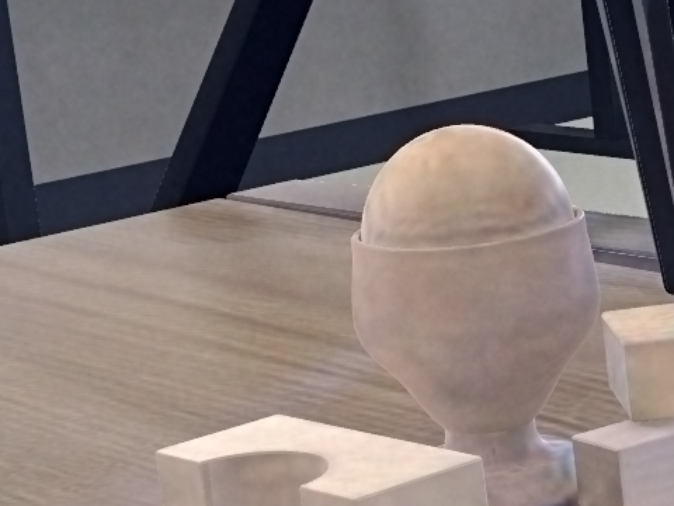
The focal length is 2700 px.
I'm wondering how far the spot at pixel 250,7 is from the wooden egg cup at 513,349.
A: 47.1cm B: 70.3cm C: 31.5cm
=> A
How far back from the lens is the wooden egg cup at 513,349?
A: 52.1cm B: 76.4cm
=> A
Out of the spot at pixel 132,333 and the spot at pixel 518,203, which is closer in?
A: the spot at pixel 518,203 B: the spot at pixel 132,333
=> A
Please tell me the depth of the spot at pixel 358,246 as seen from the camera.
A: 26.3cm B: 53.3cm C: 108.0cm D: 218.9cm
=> B
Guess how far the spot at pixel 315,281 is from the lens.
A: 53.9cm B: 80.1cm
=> B
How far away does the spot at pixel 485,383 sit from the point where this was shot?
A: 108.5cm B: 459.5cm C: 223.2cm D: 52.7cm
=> D
